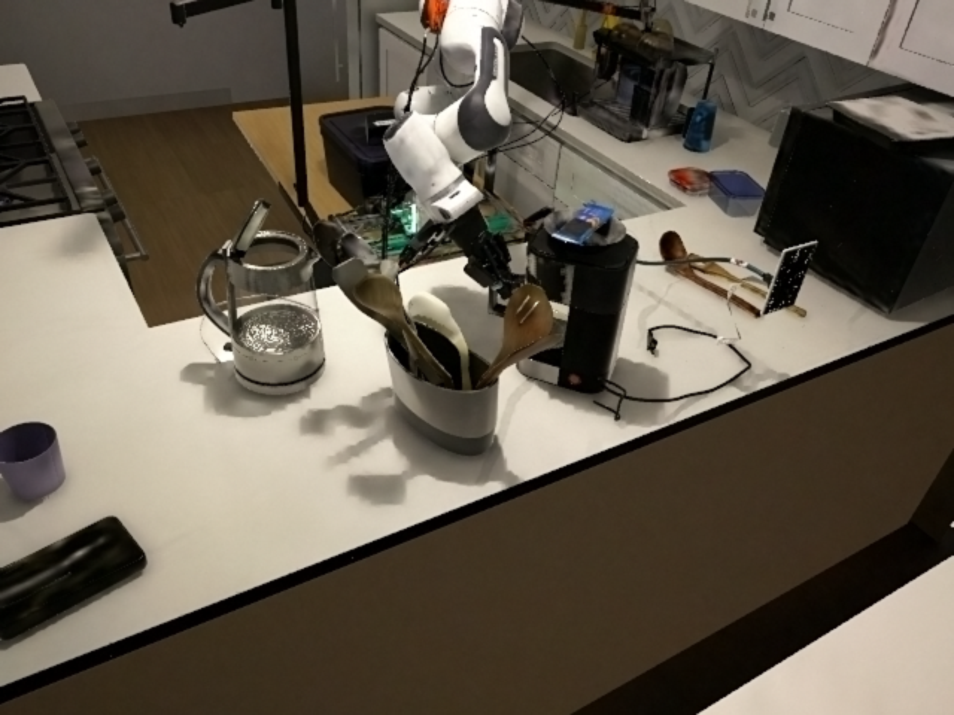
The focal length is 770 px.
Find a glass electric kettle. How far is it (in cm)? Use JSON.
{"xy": [275, 283], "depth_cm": 118.1}
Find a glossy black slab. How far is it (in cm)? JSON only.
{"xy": [94, 568], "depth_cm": 97.7}
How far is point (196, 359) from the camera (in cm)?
135.8
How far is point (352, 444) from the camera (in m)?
1.22
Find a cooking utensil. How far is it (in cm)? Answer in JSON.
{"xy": [537, 344], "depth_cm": 104.4}
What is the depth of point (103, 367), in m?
1.32
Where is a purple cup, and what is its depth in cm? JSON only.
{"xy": [29, 453], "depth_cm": 112.0}
